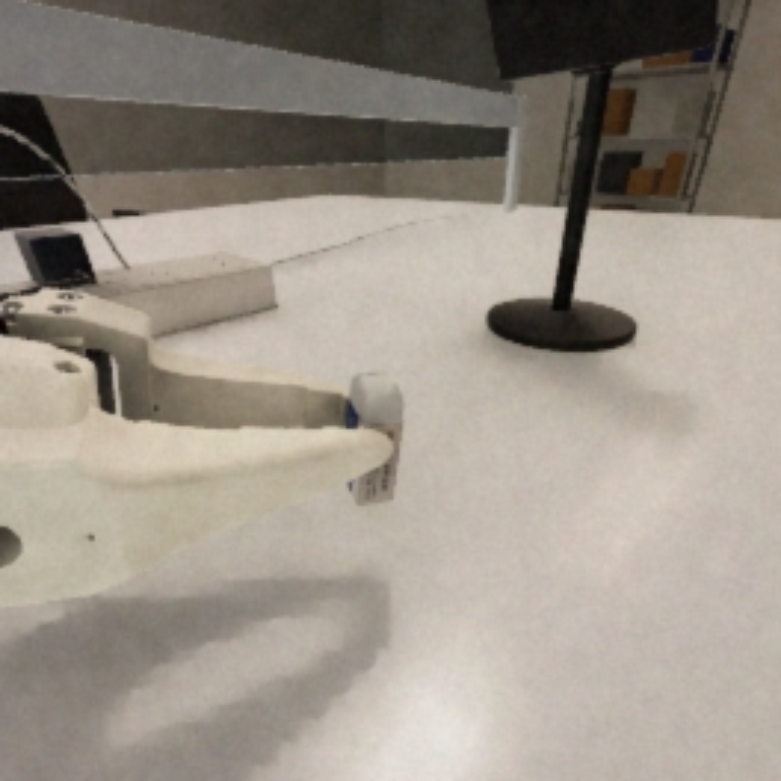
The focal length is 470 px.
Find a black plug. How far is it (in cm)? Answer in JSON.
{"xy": [45, 261], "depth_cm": 30.7}
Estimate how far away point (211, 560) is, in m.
0.16
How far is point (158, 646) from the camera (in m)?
0.13
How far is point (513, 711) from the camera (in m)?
0.12
